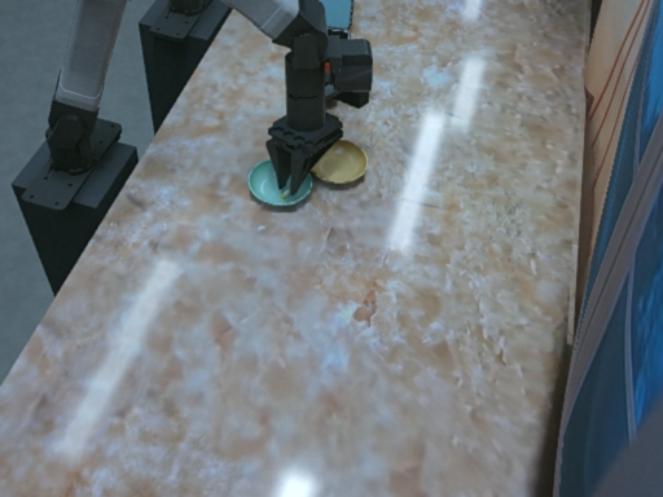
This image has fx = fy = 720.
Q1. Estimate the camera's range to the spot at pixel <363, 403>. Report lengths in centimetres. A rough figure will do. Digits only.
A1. 92

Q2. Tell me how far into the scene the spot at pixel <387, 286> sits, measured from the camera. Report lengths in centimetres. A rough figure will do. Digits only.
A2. 103

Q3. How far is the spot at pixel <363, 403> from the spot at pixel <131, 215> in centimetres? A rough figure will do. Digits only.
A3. 45

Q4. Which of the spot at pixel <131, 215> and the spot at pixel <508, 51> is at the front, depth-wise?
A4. spot at pixel <131, 215>

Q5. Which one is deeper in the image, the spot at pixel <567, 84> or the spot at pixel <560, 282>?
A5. spot at pixel <567, 84>

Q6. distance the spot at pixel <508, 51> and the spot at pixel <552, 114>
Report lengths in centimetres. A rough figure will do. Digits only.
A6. 19

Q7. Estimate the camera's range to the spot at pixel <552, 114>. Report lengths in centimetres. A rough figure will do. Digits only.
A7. 130

